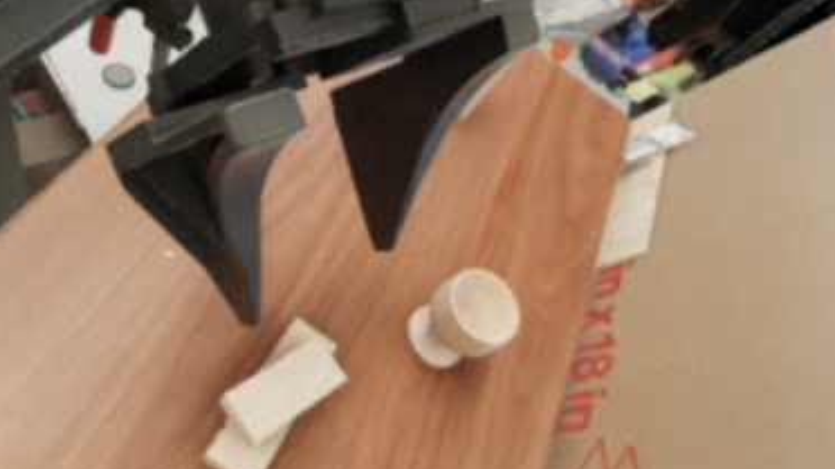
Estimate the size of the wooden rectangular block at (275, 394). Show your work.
Actual span ≈ 6.1 cm
Opposite edges: (233, 424), (332, 356)
Span in pixels = √((332 - 233)² + (424 - 356)²) = 120 px
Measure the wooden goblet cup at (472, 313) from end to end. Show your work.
Actual span ≈ 6.9 cm
Opposite edges: (415, 352), (509, 289)
Span in pixels = √((509 - 415)² + (352 - 289)²) = 113 px
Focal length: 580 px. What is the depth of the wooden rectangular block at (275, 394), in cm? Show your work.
Depth = focal length × actual span / span in pixels = 580 × 6.1 / 120 = 29.5 cm
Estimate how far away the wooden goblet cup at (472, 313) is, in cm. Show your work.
Depth = focal length × actual span / span in pixels = 580 × 6.9 / 113 = 35.4 cm
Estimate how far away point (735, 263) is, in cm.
38.6
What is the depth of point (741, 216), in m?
0.410
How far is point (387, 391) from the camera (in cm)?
34.9
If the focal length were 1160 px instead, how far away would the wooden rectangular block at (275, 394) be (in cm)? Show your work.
Depth = focal length × actual span / span in pixels = 1160 × 6.1 / 120 = 59.0 cm
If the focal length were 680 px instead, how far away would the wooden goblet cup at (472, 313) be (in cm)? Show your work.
Depth = focal length × actual span / span in pixels = 680 × 6.9 / 113 = 41.5 cm
